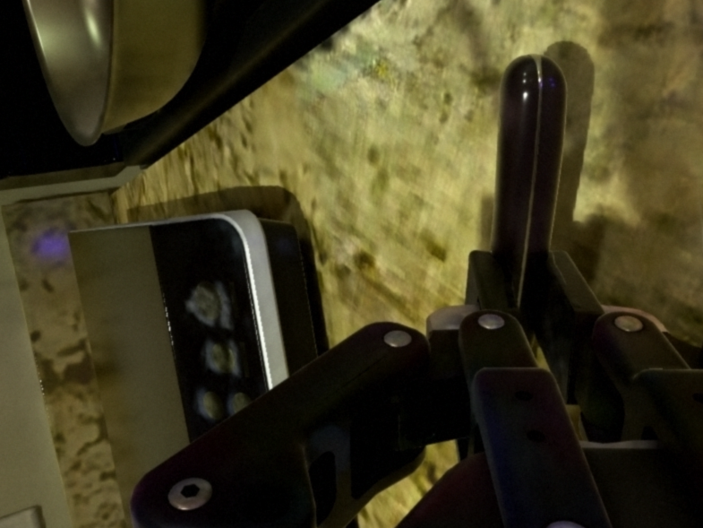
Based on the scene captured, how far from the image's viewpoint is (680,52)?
142 mm

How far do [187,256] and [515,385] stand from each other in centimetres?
23.3

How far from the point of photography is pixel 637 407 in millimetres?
101

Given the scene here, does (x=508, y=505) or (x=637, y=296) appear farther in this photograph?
(x=637, y=296)

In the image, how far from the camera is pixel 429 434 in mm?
122

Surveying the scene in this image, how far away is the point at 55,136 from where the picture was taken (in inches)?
21.67

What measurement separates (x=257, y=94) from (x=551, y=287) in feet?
0.739

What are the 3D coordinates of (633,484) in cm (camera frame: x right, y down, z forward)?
(3.8, 3.0, 8.7)

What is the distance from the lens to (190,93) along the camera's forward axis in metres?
0.383

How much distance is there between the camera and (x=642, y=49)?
0.148 metres

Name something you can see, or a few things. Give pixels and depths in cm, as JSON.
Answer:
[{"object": "paring knife", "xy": [523, 169], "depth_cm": 14.2}]

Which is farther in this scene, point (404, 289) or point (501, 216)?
point (404, 289)

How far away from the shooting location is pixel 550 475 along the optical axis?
0.079m

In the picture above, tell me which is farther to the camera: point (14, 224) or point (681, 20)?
point (14, 224)

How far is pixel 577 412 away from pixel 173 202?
383mm

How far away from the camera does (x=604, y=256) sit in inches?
6.61

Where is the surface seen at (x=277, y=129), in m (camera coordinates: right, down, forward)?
(-0.036, -0.065, 0.322)

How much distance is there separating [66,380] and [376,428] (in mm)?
620
